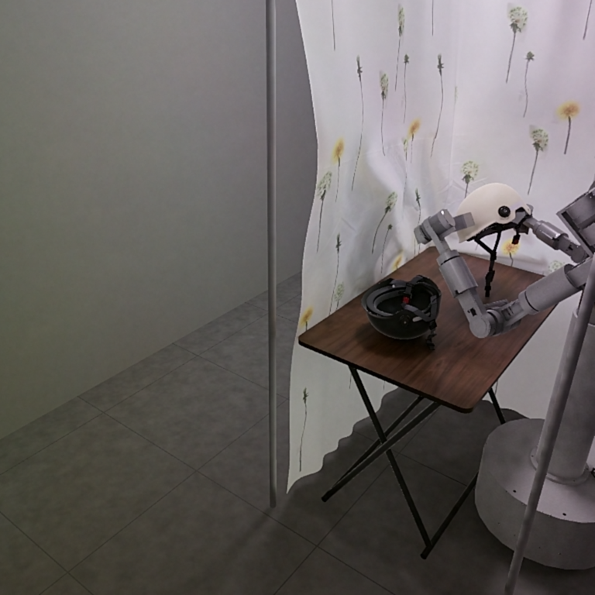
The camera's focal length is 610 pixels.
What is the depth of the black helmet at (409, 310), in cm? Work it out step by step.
True span: about 24.9 cm
Edge pixels: (361, 304), (438, 314)
Span in the image = sqrt((438 - 361)^2 + (314 - 304)^2) = 78 px
Depth = focal length * true span / span in the image = 610 * 24.9 / 78 = 194.7 cm
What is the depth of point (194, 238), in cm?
320.5
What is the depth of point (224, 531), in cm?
219.2
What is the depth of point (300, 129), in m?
3.66
